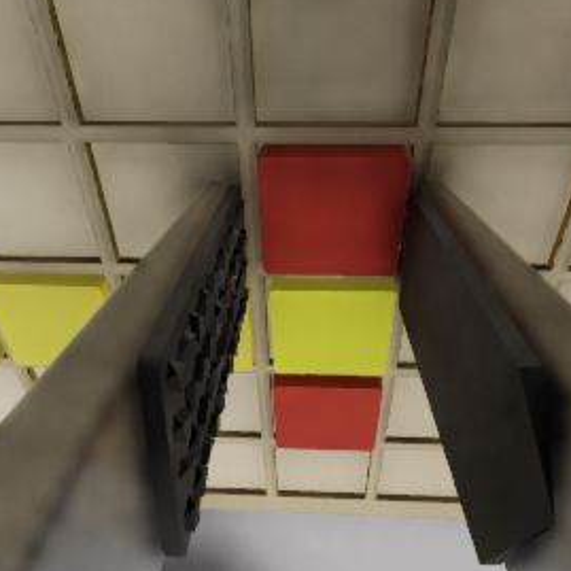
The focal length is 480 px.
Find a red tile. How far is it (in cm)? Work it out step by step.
Position in the image: (355, 204)
Endpoints: (259, 210), (404, 210)
Span in pixels = 404 − 259 = 145 px
Actual span ≈ 2.5 cm
Distance = focal length × actual span ÷ span in pixels = 480 × 2.5 ÷ 145 = 8.3 cm
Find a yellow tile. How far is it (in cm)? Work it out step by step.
Position in the image: (319, 325)
Endpoints: (272, 324), (392, 327)
Span in pixels = √((392 − 272)² + (327 − 324)²) = 120 px
Actual span ≈ 2.5 cm
Distance = focal length × actual span ÷ span in pixels = 480 × 2.5 ÷ 120 = 10.0 cm
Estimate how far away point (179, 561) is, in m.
0.192
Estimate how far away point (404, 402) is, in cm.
12.1
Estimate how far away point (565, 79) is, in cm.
7.5
